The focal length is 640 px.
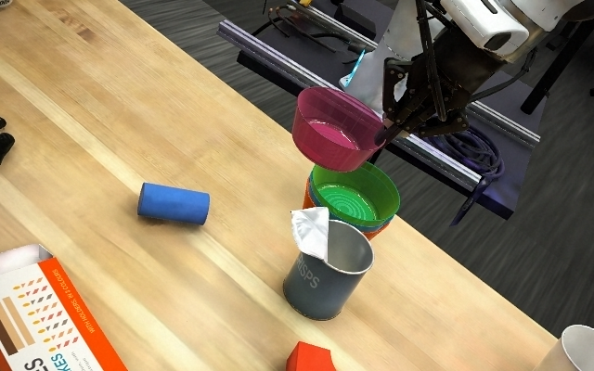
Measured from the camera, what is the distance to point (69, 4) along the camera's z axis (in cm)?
100.8

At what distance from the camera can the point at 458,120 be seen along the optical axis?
29.30 inches

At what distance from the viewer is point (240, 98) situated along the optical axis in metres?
0.989

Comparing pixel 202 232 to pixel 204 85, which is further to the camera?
pixel 204 85

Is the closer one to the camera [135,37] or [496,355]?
[496,355]

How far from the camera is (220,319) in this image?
0.678 m

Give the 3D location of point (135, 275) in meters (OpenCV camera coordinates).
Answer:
(-0.171, 0.095, 0.680)

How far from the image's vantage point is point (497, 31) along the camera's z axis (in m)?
0.613

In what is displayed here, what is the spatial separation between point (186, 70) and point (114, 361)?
0.534 metres

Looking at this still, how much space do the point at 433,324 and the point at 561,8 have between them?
0.387 meters

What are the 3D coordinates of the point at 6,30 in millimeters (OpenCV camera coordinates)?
(-407, -218, 904)

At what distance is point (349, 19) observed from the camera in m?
1.449

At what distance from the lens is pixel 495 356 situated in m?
0.785

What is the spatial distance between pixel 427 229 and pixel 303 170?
1.781 meters

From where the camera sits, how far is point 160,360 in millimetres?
619

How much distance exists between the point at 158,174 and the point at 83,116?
0.430ft

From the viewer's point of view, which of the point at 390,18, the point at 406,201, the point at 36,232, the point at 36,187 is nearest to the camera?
the point at 36,232
